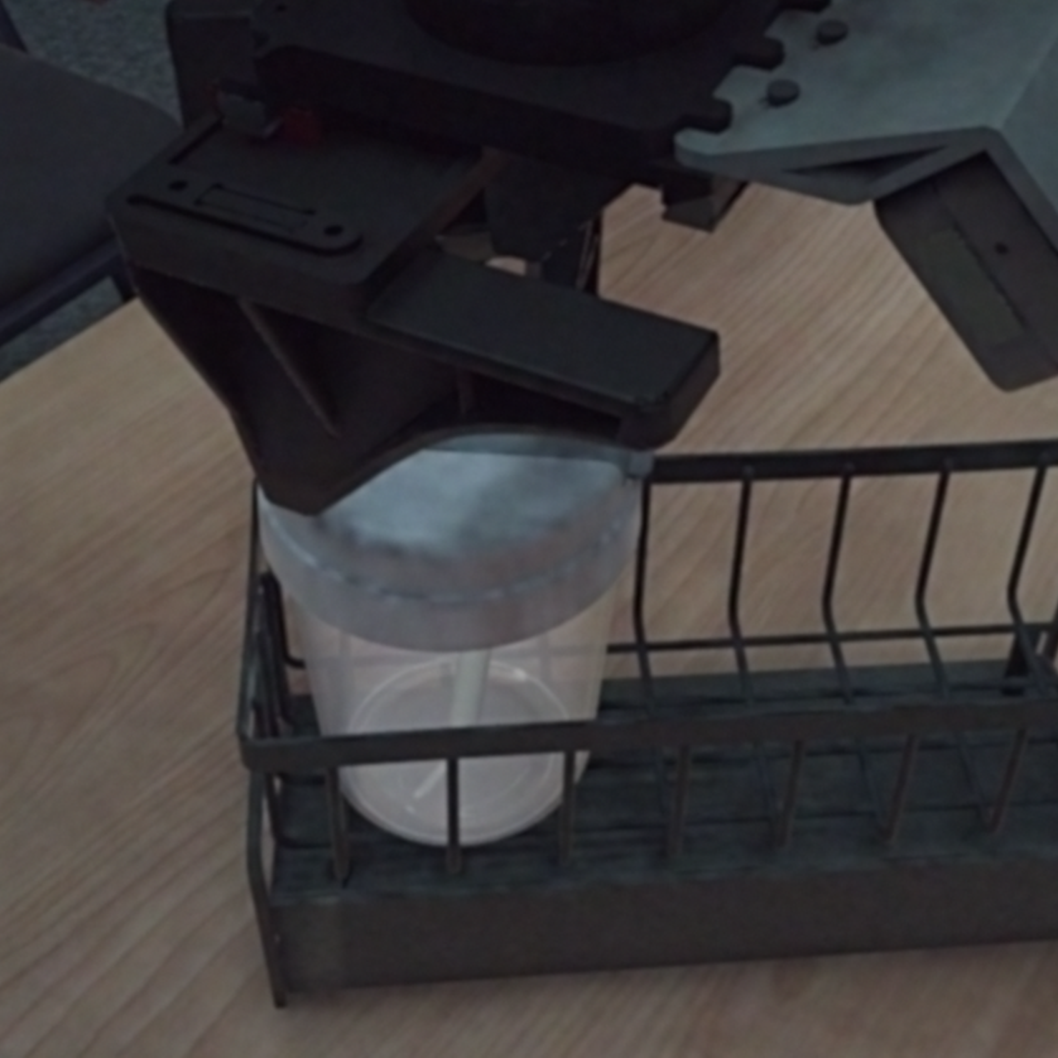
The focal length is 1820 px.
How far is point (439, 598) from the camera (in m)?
0.371
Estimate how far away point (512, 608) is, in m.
0.376
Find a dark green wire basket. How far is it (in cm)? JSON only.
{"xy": [1033, 841], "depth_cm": 46.6}
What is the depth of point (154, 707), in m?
0.535
